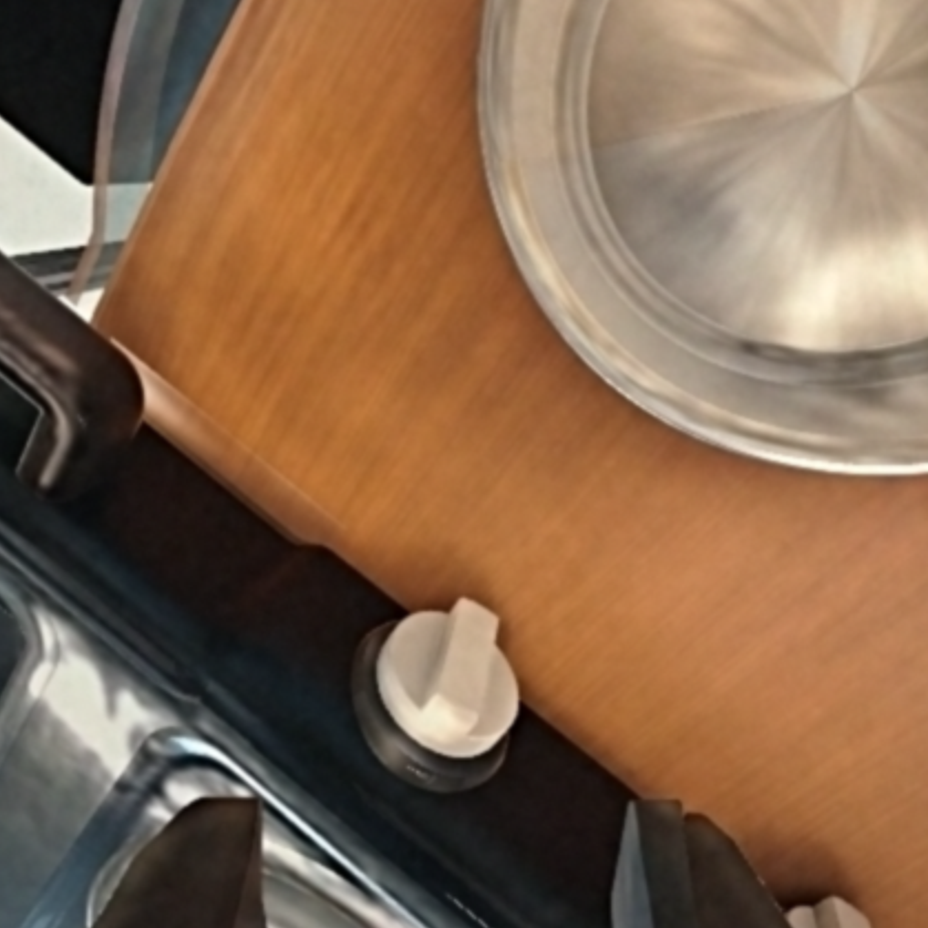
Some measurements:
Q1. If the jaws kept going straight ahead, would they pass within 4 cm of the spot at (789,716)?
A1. No

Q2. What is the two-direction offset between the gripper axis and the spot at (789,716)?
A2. 6.5 cm to the right, 2.1 cm down

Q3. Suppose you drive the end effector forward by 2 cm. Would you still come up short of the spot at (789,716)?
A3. Yes

